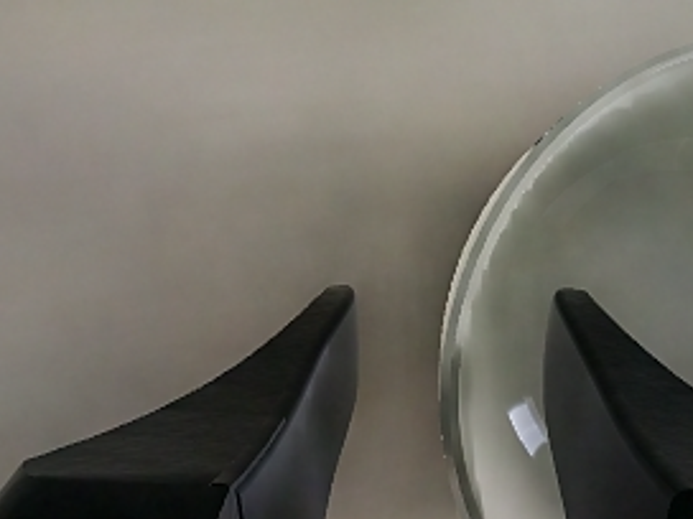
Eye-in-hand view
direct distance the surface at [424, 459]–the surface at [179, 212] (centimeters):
8.4
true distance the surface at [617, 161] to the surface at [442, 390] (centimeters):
7.5
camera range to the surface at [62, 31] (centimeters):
14.2
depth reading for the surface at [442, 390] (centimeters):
10.2
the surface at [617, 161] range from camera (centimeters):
13.8
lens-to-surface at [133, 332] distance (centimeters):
15.2
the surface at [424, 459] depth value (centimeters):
16.2
